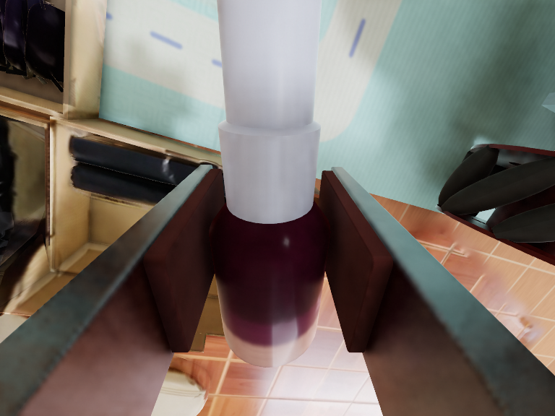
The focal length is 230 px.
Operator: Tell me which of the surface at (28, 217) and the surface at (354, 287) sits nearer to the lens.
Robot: surface at (354, 287)
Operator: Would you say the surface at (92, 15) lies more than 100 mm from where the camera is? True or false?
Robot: true
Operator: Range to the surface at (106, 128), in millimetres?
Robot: 211
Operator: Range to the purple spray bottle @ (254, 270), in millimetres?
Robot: 47
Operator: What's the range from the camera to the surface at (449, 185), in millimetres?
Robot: 256
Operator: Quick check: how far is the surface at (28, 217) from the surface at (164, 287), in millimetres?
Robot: 310
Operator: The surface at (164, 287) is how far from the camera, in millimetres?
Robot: 36
